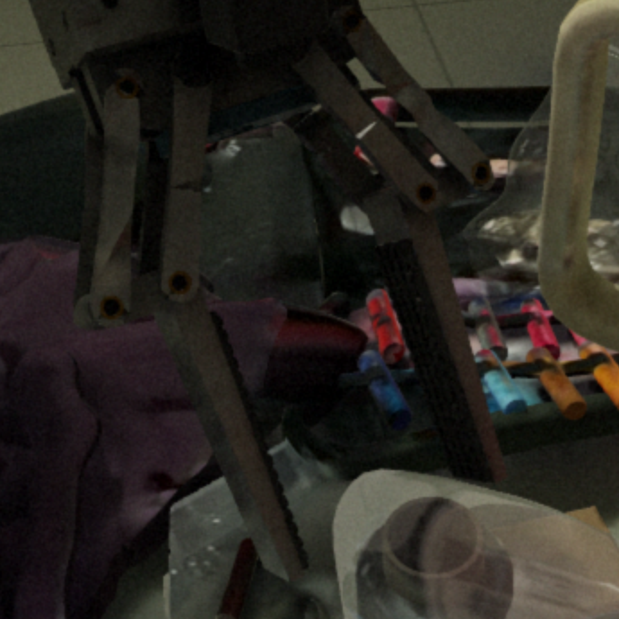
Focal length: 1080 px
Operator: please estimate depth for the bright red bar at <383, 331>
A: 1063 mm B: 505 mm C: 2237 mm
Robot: B
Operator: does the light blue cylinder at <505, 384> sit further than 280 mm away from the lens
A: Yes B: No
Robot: A
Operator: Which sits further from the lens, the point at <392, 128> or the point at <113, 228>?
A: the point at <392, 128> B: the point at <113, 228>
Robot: A
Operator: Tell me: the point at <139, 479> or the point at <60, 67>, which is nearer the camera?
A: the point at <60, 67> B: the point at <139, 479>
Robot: A
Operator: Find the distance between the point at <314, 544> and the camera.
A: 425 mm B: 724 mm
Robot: A
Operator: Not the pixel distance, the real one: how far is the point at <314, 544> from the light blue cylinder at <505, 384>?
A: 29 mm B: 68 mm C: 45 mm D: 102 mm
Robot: D
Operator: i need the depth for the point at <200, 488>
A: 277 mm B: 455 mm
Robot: B
